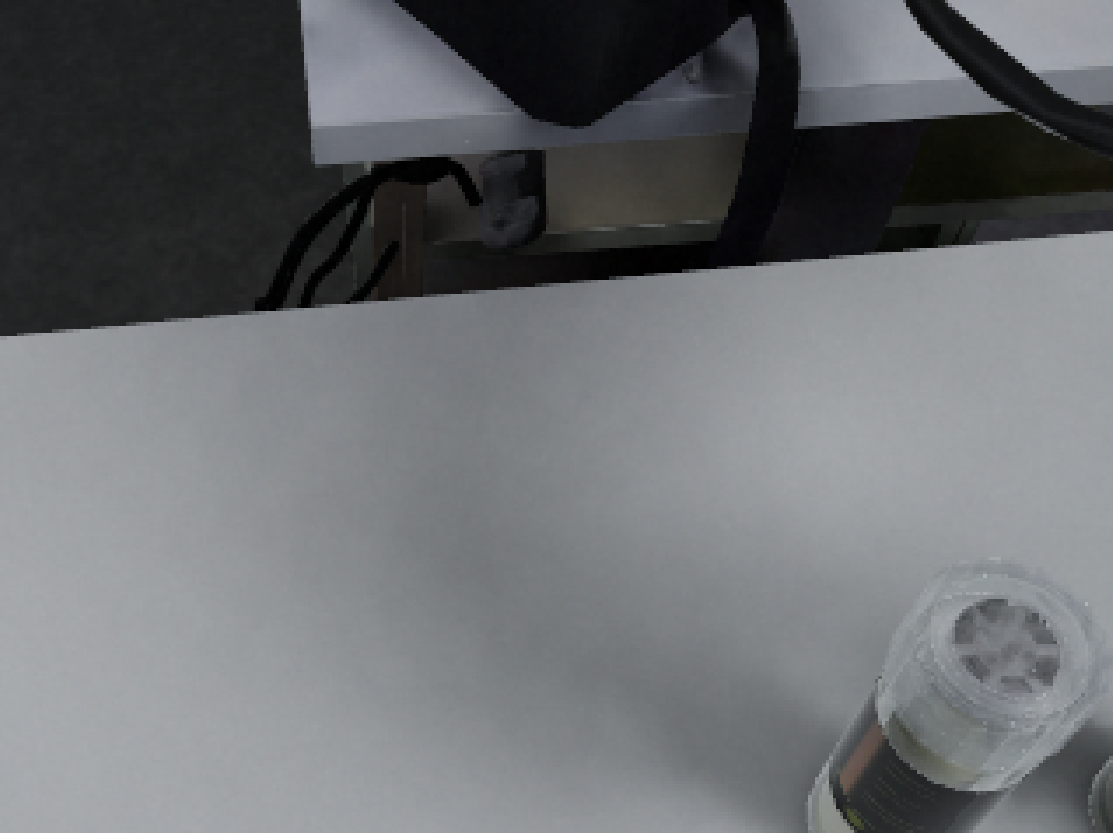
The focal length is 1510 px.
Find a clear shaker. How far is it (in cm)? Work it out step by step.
Position in the image: (974, 726)
Edges: (883, 665), (1014, 784)
Size in pixels = sqrt((1014 - 883)**2 + (784 - 665)**2) = 177 px
Physical size ~ 4.4 cm
Depth = focal length * physical size / size in pixels = 1510 * 4.4 / 177 = 37.5 cm
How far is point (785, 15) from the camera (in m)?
0.610
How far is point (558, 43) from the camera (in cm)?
58.9
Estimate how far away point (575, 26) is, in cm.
57.8
